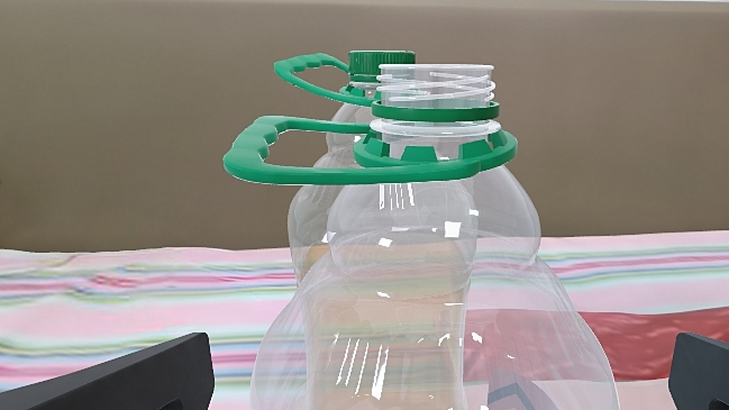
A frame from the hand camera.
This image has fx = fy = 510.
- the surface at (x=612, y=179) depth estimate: 768 millimeters
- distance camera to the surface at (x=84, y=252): 783 millimeters
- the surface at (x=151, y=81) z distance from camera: 766 millimeters
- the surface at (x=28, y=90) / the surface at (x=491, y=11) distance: 672 millimeters
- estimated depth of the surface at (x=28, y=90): 769 millimeters
